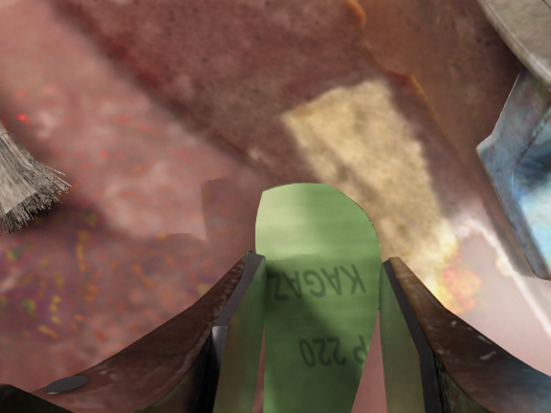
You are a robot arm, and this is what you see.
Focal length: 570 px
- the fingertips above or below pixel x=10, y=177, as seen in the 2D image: below
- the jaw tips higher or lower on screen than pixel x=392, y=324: higher
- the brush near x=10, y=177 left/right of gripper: left
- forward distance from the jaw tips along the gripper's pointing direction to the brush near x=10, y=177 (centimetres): 2.3
